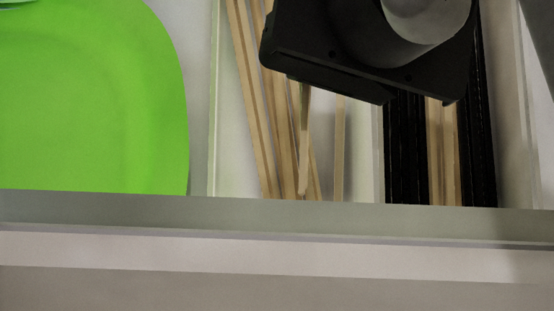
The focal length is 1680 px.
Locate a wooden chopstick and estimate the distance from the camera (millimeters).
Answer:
[232,16], 1013 millimeters

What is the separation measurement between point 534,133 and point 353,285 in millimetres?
234

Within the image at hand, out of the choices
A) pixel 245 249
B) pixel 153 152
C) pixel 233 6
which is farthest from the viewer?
pixel 233 6

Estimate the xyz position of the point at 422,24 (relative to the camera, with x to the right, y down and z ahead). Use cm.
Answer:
(6.1, -5.5, 70.6)

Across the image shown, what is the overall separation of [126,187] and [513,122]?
0.222 m

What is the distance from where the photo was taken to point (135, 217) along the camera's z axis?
76.0 cm

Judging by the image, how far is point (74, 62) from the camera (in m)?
0.977

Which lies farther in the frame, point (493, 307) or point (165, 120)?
point (165, 120)

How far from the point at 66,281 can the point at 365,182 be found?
0.800 feet

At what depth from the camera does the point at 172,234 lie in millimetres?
760

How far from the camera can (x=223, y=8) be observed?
3.349 ft

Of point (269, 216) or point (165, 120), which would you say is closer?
point (269, 216)

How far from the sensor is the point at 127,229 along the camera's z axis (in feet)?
2.490

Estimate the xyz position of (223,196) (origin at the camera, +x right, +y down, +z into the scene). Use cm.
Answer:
(-3.0, 2.3, 95.1)

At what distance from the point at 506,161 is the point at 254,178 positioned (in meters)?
0.144

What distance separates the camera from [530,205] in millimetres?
911

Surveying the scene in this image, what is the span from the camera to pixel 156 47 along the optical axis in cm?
96.2

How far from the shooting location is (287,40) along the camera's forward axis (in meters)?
0.777
